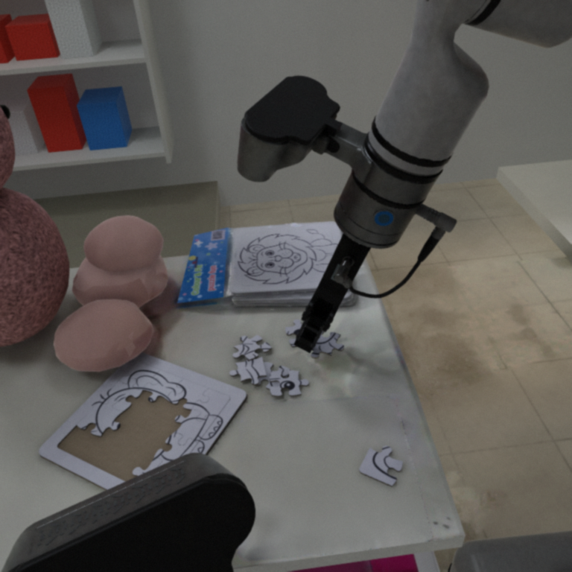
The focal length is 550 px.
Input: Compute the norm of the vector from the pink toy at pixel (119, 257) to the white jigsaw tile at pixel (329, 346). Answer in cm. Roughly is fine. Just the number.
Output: 24
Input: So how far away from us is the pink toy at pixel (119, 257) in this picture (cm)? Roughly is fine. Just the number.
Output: 57
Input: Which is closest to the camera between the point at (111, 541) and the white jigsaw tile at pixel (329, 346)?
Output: point at (111, 541)
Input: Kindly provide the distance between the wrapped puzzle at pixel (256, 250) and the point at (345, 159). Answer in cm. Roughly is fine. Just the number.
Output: 30
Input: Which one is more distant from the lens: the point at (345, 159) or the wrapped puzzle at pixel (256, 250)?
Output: wrapped puzzle at pixel (256, 250)
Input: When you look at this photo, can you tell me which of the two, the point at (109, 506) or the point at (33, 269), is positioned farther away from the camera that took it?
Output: point at (33, 269)
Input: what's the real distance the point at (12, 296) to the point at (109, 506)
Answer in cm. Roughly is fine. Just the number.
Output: 34
